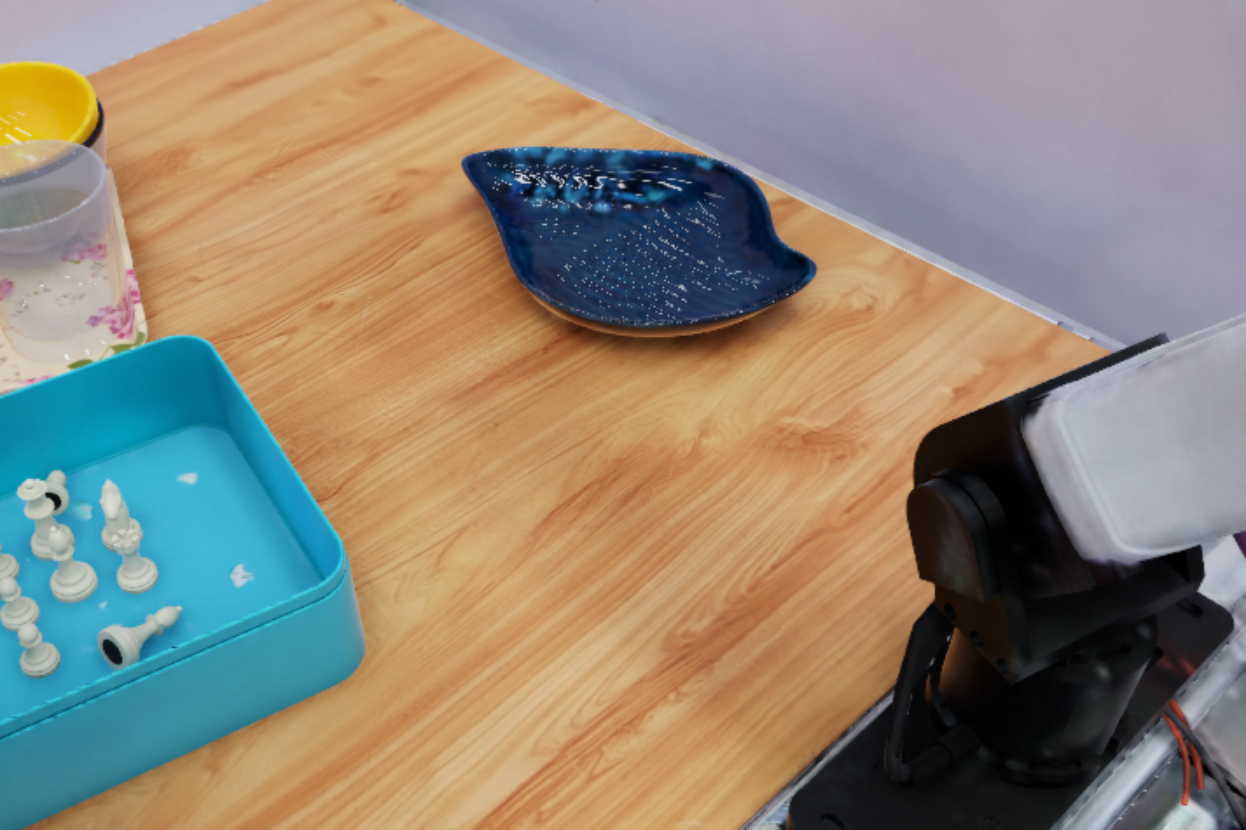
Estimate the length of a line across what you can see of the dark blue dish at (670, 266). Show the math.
Actual size ≈ 16.1 cm
Opposite edges: (499, 238), (793, 248)
Apparent size = √((793 - 499)² + (248 - 238)²) = 294 px
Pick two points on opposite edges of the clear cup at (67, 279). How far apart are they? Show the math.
Actual size ≈ 11.6 cm
Opposite edges: (1, 147), (103, 351)
Apparent size = √((103 - 1)² + (351 - 147)²) = 228 px
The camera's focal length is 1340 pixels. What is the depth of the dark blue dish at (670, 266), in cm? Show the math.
Depth = focal length × actual size / apparent size = 1340 × 16.1 / 294 = 73.4 cm
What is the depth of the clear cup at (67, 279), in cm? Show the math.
Depth = focal length × actual size / apparent size = 1340 × 11.6 / 228 = 68.2 cm
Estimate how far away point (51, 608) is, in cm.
59.1
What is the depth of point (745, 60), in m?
0.866
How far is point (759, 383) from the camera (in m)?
0.682
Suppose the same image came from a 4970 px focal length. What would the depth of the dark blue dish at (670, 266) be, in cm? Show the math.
Depth = focal length × actual size / apparent size = 4970 × 16.1 / 294 = 272.2 cm
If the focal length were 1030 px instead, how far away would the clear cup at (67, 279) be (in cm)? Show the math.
Depth = focal length × actual size / apparent size = 1030 × 11.6 / 228 = 52.4 cm
